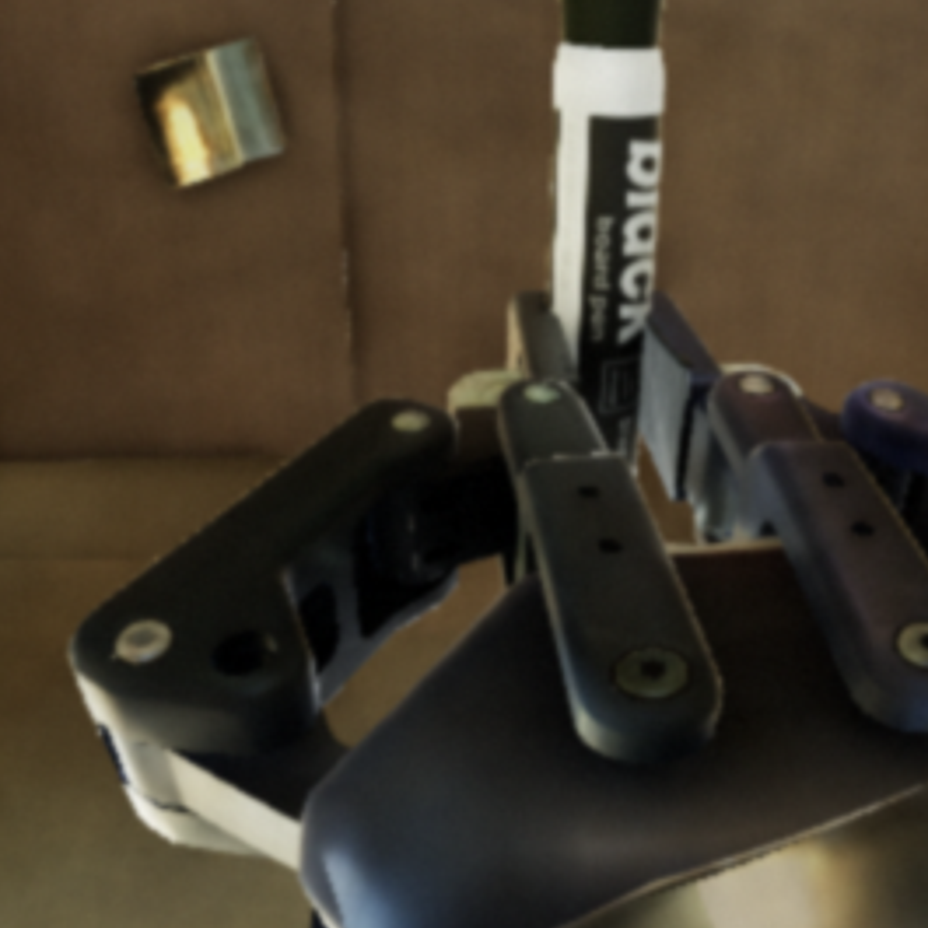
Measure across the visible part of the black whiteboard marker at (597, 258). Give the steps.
Real size ≈ 1.7 cm
Edge pixels: (546, 257), (654, 261)
Apparent size = √((654 - 546)² + (261 - 257)²) = 108 px
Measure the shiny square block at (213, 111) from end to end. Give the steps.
Real size ≈ 4.6 cm
Edge pixels: (147, 132), (272, 93)
Apparent size = √((272 - 147)² + (132 - 93)²) = 131 px
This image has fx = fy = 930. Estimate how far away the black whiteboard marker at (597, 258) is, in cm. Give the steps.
Distance from the camera = focal length · real size / apparent size = 930 · 1.7 / 108 = 14.6 cm
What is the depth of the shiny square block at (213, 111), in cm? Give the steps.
Distance from the camera = focal length · real size / apparent size = 930 · 4.6 / 131 = 32.7 cm
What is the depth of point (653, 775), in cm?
6.8
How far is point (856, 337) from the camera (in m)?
0.36
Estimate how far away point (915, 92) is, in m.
0.31
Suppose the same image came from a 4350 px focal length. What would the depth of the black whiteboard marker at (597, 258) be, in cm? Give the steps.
Distance from the camera = focal length · real size / apparent size = 4350 · 1.7 / 108 = 68.5 cm
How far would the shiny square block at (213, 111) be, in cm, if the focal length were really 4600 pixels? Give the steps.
Distance from the camera = focal length · real size / apparent size = 4600 · 4.6 / 131 = 161.5 cm
